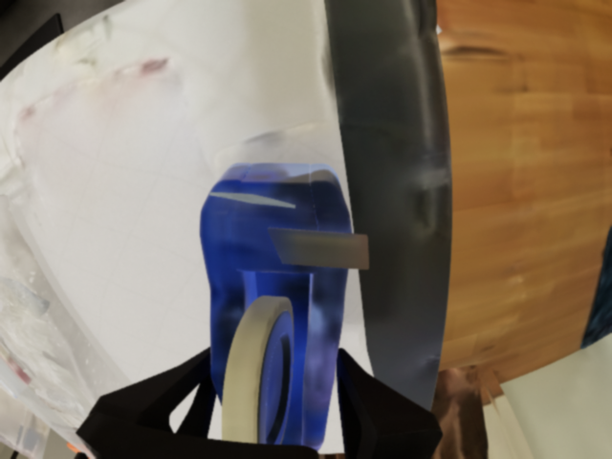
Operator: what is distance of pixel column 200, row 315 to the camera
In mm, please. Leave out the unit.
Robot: 205
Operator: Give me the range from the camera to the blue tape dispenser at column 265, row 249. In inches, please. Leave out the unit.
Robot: 4.8
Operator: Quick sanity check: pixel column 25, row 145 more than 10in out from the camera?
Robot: No.
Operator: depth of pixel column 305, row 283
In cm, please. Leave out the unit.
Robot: 17.5
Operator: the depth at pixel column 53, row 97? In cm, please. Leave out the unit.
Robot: 13.2
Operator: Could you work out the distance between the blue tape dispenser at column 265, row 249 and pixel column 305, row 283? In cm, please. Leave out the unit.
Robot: 6.1
